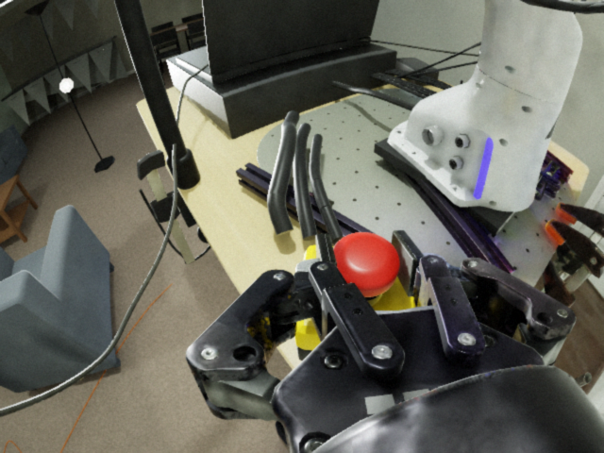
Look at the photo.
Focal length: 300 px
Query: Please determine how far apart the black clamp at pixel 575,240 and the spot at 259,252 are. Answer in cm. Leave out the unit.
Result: 41.2
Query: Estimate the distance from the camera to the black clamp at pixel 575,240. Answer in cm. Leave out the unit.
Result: 28.1
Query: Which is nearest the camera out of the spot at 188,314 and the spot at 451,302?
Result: spot at 451,302
